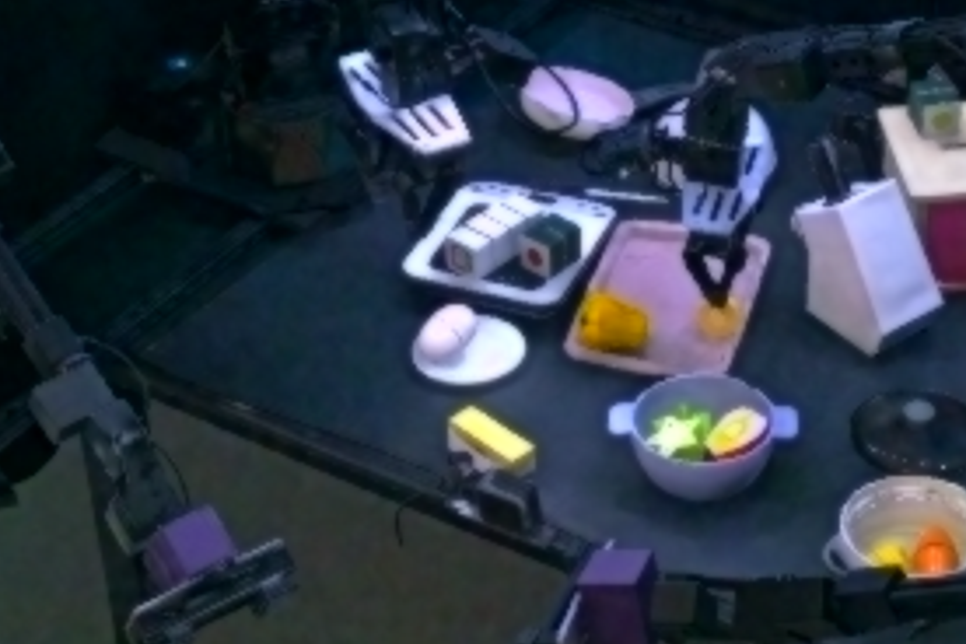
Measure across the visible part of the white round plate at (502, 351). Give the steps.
Real size ≈ 9.7 cm
Opposite edges: (422, 370), (521, 335)
Size in pixels = √((521 − 422)² + (370 − 335)²) = 105 px
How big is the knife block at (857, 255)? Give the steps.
Real size ≈ 14.0 cm
Opposite edges: (837, 203), (892, 346)
Size in pixels = √((892 − 837)² + (346 − 203)²) = 153 px
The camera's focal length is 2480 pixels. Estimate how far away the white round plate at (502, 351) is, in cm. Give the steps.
Distance from the camera = focal length × real size ÷ size in pixels = 2480 × 9.7 ÷ 105 = 229.1 cm
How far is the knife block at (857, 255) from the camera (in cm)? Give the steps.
Distance from the camera = focal length × real size ÷ size in pixels = 2480 × 14.0 ÷ 153 = 226.9 cm
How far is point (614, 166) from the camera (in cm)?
212.2
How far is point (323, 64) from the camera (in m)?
2.36
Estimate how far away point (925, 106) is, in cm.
226.2
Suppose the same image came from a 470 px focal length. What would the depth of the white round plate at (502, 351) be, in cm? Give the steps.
Distance from the camera = focal length × real size ÷ size in pixels = 470 × 9.7 ÷ 105 = 43.4 cm
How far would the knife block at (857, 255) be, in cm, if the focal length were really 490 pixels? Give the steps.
Distance from the camera = focal length × real size ÷ size in pixels = 490 × 14.0 ÷ 153 = 44.8 cm
